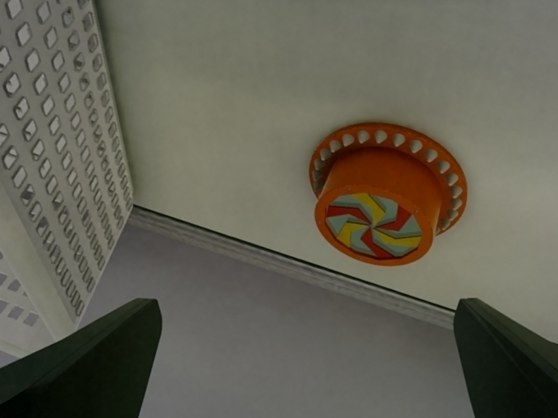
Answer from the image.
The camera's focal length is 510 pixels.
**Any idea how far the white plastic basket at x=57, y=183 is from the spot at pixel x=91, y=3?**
84 mm.

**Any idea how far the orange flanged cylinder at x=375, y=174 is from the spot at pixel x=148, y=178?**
164 mm.

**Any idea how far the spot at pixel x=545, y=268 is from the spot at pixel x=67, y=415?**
242 mm.

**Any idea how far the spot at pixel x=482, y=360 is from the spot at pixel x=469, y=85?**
119 mm.

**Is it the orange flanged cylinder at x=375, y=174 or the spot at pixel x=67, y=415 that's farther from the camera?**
The orange flanged cylinder at x=375, y=174.

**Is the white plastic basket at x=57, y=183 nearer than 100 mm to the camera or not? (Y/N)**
N.

